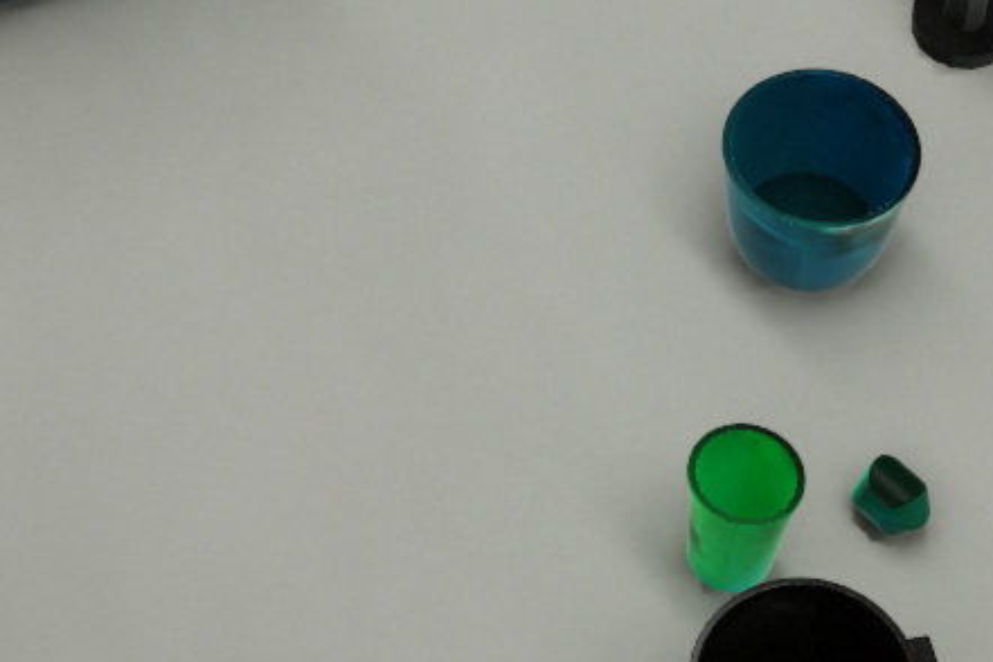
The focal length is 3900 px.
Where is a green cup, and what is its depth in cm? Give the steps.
Pixel: (746, 503)
Opposite edges: (689, 507), (796, 507)
Apparent size = 796 - 689 = 107 px
Real size ≈ 5.7 cm
Depth = focal length × real size / apparent size = 3900 × 5.7 / 107 = 207.8 cm
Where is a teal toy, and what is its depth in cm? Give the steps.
Pixel: (904, 503)
Opposite edges: (866, 470), (923, 526)
Apparent size = √((923 - 866)² + (526 - 470)²) = 80 px
Real size ≈ 4.1 cm
Depth = focal length × real size / apparent size = 3900 × 4.1 / 80 = 199.9 cm
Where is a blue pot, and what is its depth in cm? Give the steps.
Pixel: (816, 212)
Opposite edges: (821, 68), (821, 289)
Apparent size = 289 - 68 = 221 px
Real size ≈ 12.1 cm
Depth = focal length × real size / apparent size = 3900 × 12.1 / 221 = 213.5 cm
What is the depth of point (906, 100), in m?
2.235
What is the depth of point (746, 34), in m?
2.254
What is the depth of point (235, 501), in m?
2.028
